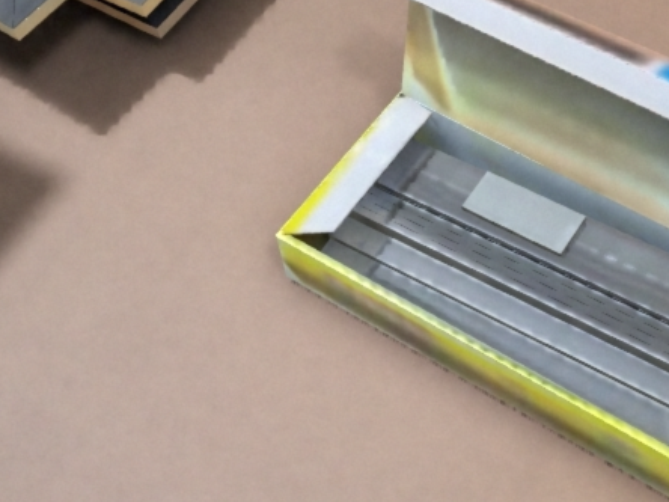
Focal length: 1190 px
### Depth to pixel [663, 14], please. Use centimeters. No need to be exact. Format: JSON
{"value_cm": 36}

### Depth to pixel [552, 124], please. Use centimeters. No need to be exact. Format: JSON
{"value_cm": 30}

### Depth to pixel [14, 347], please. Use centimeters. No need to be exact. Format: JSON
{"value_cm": 33}

